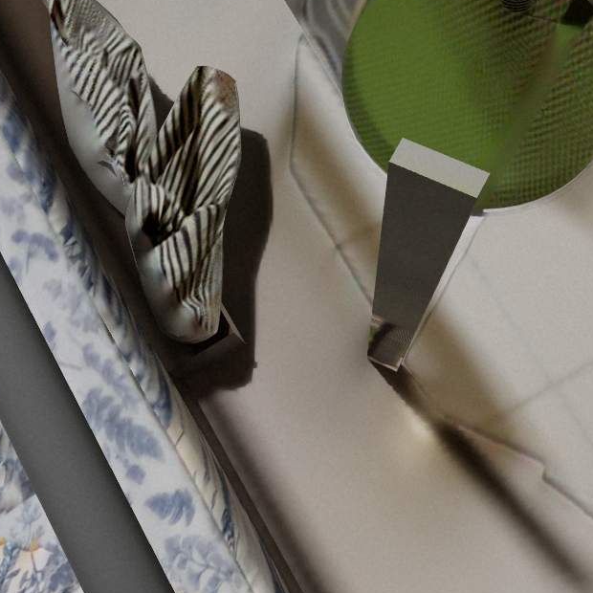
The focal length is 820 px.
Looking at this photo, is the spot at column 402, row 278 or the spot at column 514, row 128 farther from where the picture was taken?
the spot at column 514, row 128
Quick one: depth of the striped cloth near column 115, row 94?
93.6 centimetres
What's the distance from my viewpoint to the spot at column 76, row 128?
93.5 centimetres
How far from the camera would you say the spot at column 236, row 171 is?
90.7 centimetres
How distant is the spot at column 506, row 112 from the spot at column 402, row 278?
56.1 centimetres
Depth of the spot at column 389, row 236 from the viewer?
44.3 centimetres
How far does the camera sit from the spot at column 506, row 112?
100.3 centimetres
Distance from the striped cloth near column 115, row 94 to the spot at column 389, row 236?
59.2 centimetres
